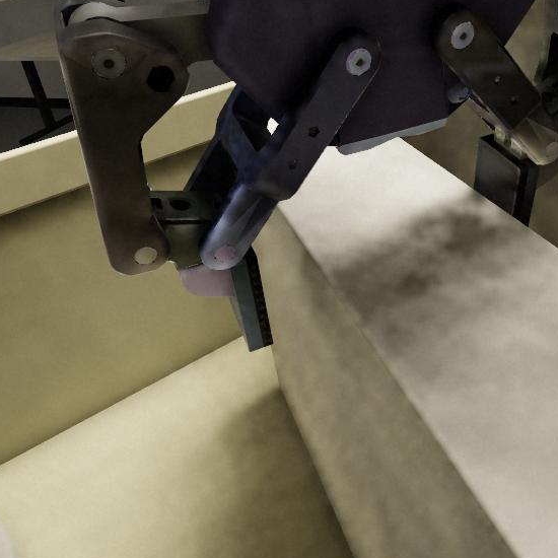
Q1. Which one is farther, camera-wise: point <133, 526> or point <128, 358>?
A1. Point <128, 358>

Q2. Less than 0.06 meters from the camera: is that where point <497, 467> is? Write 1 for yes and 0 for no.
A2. 0

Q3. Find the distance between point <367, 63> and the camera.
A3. 0.121 meters

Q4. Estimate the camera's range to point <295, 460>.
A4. 0.328 meters

